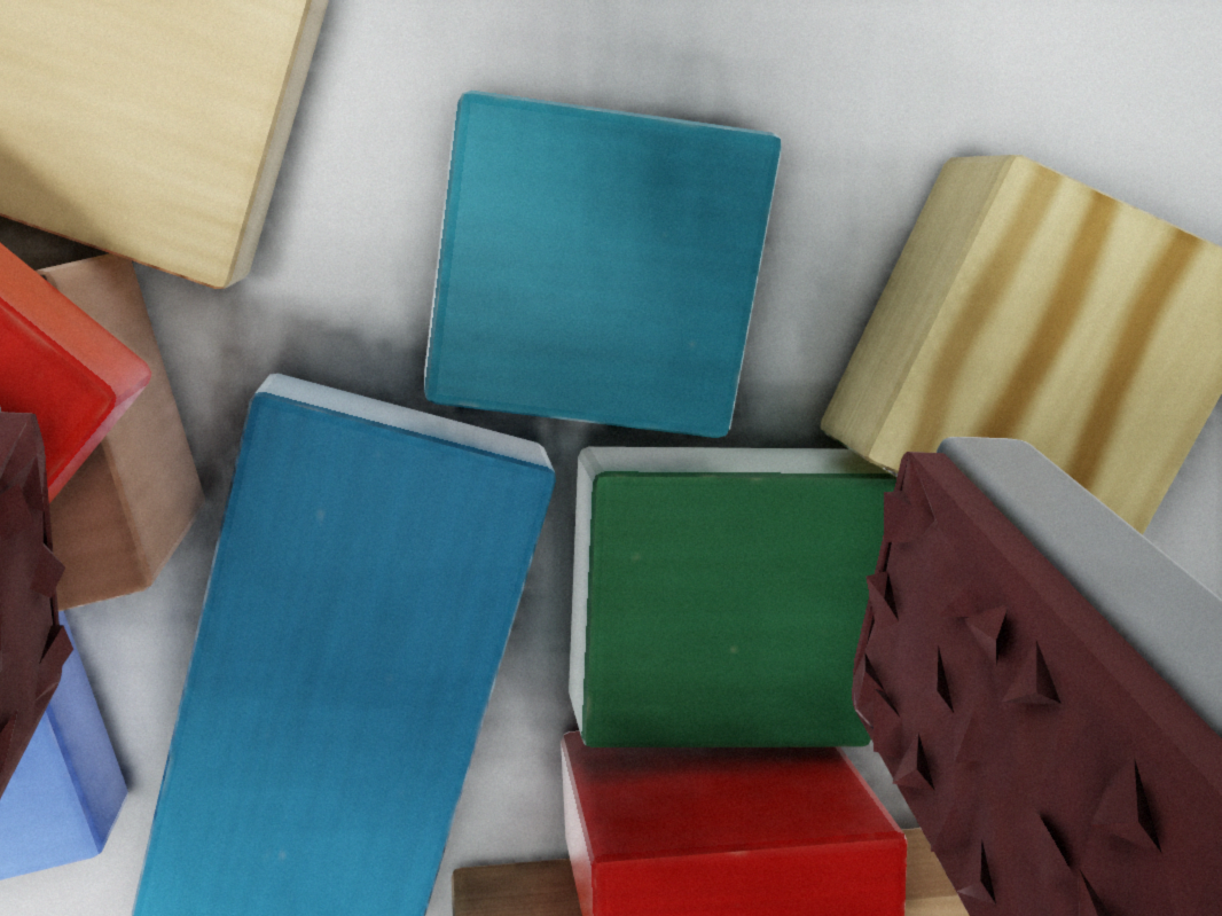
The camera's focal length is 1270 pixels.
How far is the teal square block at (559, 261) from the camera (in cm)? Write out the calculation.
Physical size ≈ 2.9 cm
Endpoints: (439, 244), (756, 289)
Size in pixels = √((756 − 439)² + (289 − 244)²) = 320 px
Distance = focal length × physical size ÷ size in pixels = 1270 × 2.9 ÷ 320 = 11.5 cm
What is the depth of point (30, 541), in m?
0.067
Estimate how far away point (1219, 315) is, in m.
0.116
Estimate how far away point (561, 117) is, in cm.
11.1
